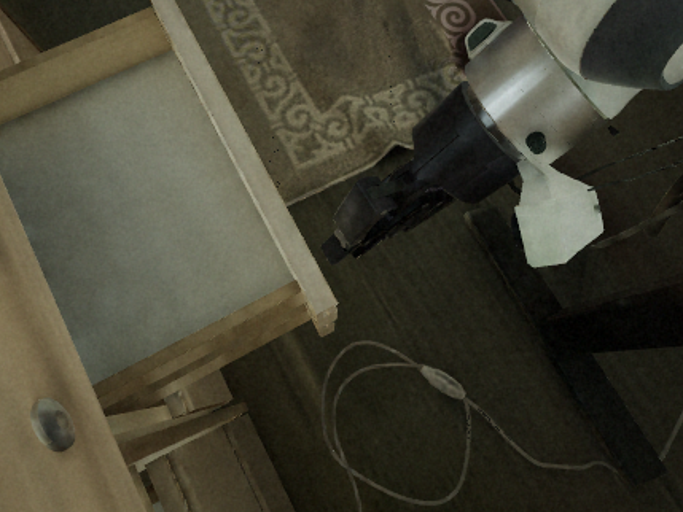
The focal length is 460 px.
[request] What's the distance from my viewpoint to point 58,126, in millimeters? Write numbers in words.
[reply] Four hundred eighty-three millimetres.
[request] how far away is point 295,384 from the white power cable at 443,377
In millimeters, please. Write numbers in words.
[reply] Three hundred two millimetres.
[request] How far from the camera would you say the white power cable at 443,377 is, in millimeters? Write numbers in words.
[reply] Nine hundred forty millimetres.
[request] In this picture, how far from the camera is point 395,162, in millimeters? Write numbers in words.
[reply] One thousand seventy-seven millimetres.
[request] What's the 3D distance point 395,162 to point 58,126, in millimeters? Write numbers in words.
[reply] Seven hundred thirty-three millimetres.
